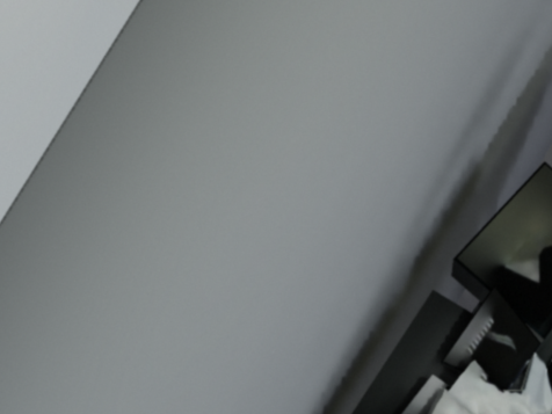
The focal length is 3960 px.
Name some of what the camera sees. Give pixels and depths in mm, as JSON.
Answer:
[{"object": "black slotted panel", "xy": [499, 360], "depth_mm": 4375}, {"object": "glossy black box", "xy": [549, 275], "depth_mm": 4410}]

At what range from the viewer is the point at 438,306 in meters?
4.411

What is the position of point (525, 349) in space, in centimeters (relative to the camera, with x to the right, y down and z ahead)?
(27.7, 15.8, 437.8)

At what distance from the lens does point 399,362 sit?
439.5 cm

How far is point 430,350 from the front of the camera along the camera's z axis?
4.398 metres

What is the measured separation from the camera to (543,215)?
4.428m

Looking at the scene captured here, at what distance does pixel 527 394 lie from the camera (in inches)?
171.58

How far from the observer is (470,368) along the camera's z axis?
4346 mm

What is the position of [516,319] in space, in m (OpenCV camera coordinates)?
(0.267, 0.125, 4.381)

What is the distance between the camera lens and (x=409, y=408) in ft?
14.308

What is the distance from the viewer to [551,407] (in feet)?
14.338
